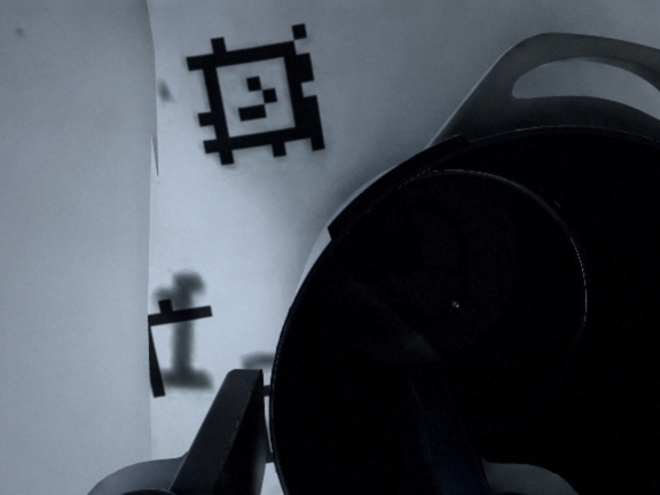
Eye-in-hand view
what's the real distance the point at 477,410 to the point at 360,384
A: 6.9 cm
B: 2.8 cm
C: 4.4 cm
C: 4.4 cm
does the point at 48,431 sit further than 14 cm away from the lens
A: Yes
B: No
A: Yes
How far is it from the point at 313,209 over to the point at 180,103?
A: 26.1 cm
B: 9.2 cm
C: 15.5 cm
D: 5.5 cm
D: 5.5 cm
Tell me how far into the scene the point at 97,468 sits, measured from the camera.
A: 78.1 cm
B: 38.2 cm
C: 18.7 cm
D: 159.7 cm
C: 18.7 cm
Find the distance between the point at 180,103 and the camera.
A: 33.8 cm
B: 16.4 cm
B: 16.4 cm
